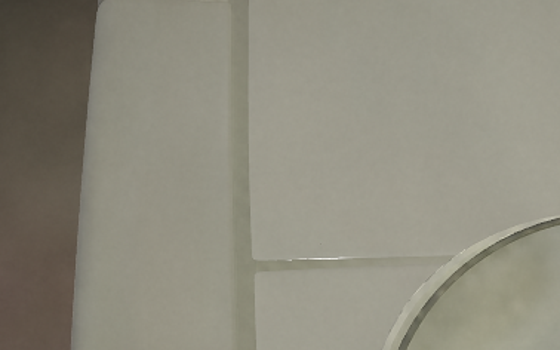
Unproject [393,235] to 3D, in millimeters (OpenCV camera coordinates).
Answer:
(31, 16, 303)

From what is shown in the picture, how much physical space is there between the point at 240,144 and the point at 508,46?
0.299ft

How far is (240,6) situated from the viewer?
1.158 ft

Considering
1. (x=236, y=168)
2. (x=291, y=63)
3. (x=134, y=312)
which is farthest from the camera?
(x=291, y=63)

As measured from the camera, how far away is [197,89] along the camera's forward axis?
1.087 ft

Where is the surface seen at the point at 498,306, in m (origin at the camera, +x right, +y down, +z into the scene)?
(0.038, 0.023, 0.192)

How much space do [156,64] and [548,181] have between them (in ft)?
0.390

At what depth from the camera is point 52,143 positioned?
1471mm

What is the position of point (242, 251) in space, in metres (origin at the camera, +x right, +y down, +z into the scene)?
(-0.010, 0.020, 0.300)

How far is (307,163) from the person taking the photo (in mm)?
317

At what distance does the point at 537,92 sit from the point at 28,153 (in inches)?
46.96

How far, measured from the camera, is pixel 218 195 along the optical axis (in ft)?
1.017

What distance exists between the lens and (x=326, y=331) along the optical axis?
0.937 ft

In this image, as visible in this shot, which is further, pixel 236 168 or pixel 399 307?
pixel 236 168

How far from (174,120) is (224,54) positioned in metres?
0.030

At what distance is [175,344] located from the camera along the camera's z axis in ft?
0.923

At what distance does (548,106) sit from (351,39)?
0.208 feet

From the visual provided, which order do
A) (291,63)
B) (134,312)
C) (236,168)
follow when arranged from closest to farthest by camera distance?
1. (134,312)
2. (236,168)
3. (291,63)

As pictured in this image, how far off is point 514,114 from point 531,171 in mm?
21

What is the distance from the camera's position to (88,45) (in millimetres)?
1571

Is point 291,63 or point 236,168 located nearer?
point 236,168

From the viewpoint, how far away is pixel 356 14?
35.2 cm
